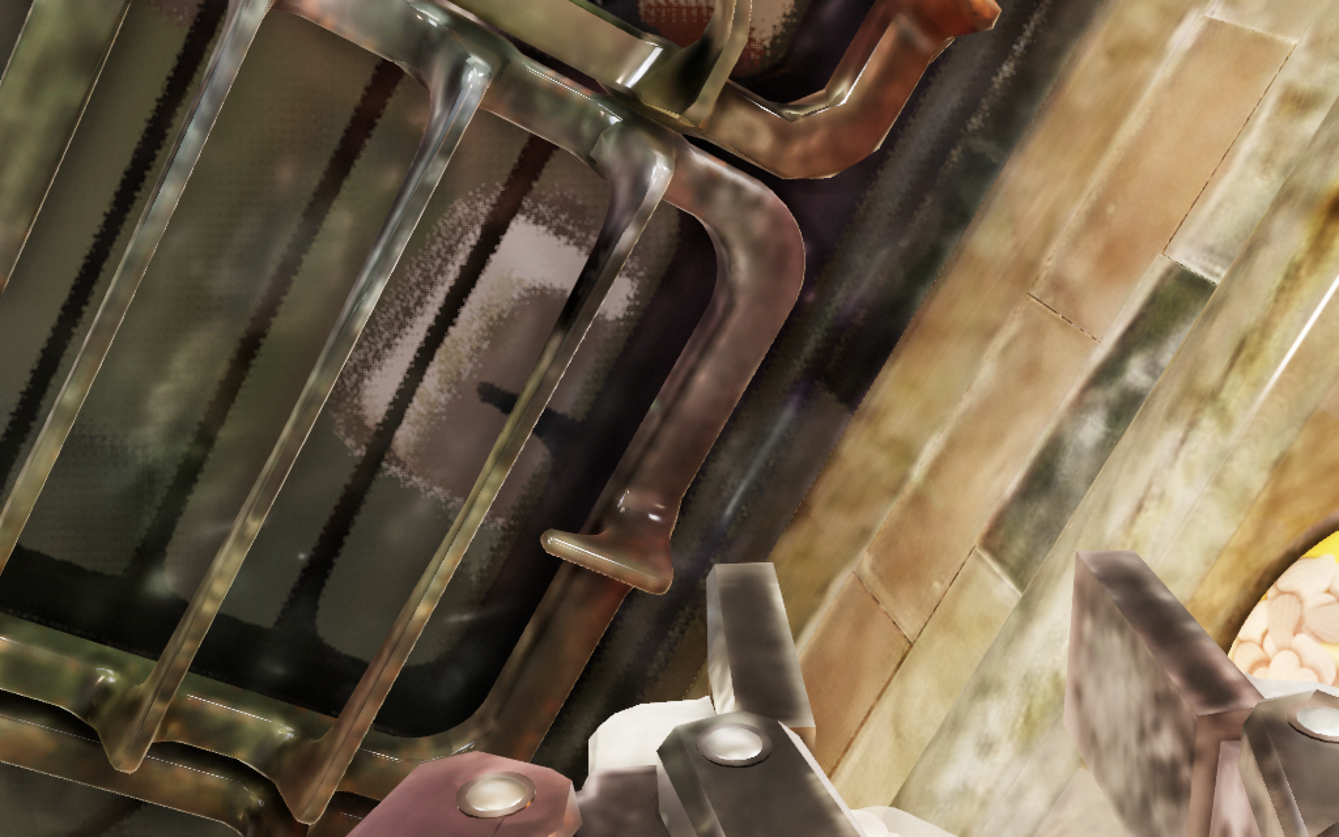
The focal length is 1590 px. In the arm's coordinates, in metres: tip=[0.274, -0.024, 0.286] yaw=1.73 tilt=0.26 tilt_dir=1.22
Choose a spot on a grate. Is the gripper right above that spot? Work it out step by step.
Grate: pixel (630, 75)
Spot straight below the gripper: (489, 110)
Offset right in the image ~ 0.035 m
Offset up in the image ~ 0.008 m
Image right, in the arm's axes = (cos(yaw), sin(yaw)) = (cos(1.73), sin(1.73)) = (-0.159, 0.987)
Image up, in the arm's axes = (-sin(yaw), cos(yaw)) = (-0.987, -0.159)
Move = offset right * image right + offset up * image up = 0.035 * (-0.159, 0.987) + 0.008 * (-0.987, -0.159) = (-0.013, 0.033) m
Target = tip + move = (0.274, -0.024) + (-0.013, 0.033) = (0.261, 0.009) m
Distance to move = sqrt((-0.013)**2 + 0.033**2) = 0.035 m
Lined up (within 0.02 m)? 0.035 >= 0.02, so no
